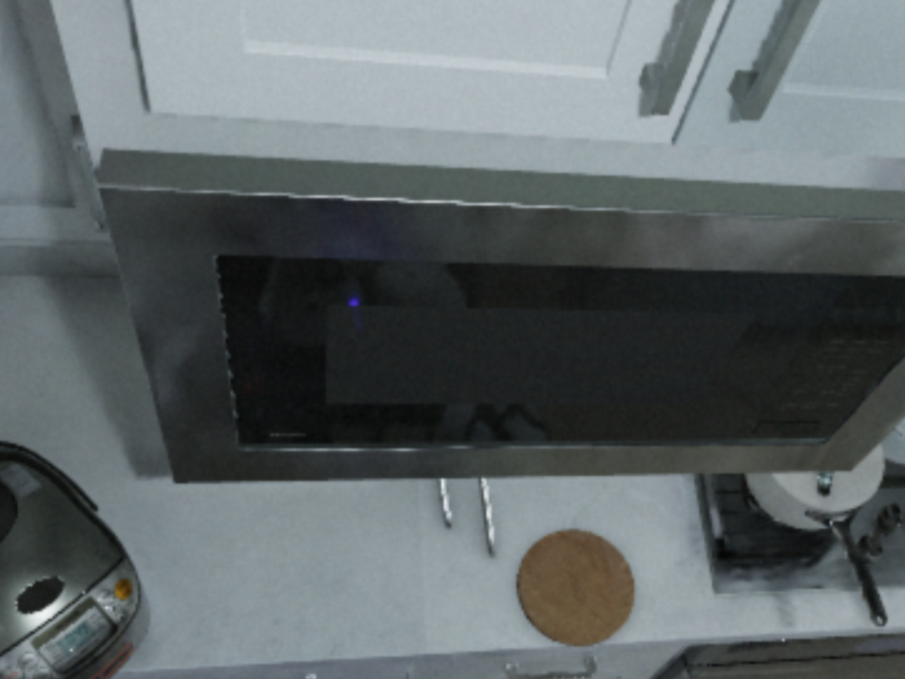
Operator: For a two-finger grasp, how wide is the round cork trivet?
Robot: I'd put it at 0.6 ft.
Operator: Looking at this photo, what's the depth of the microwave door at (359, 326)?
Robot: 3.0 ft or so.
